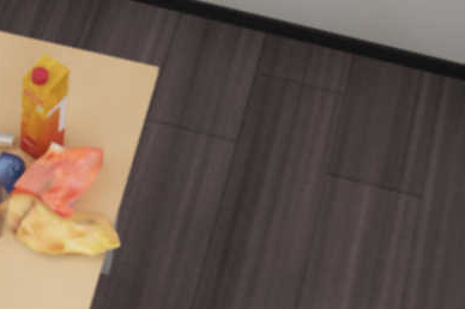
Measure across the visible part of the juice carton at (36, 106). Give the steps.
Real span ≈ 9.0 cm
Endpoints: (21, 105), (66, 108)
Span in the image = √((66 - 21)² + (108 - 105)²) = 45 px
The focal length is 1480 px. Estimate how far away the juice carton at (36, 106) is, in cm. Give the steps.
Depth = focal length · real span / span in the image = 1480 · 9.0 / 45 = 296.0 cm
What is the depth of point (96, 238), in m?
2.832
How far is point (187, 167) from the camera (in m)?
3.879
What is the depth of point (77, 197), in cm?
283.7
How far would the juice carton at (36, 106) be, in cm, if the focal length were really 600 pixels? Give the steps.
Depth = focal length · real span / span in the image = 600 · 9.0 / 45 = 120.0 cm
